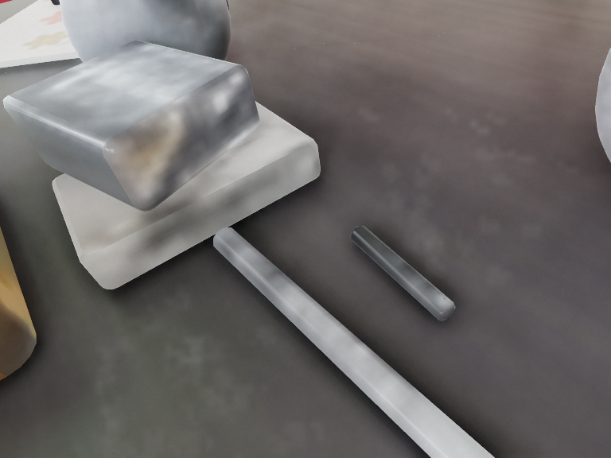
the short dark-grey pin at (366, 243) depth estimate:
90 millimetres
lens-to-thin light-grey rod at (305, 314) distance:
76 millimetres
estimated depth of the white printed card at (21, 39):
236 millimetres
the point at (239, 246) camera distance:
91 millimetres
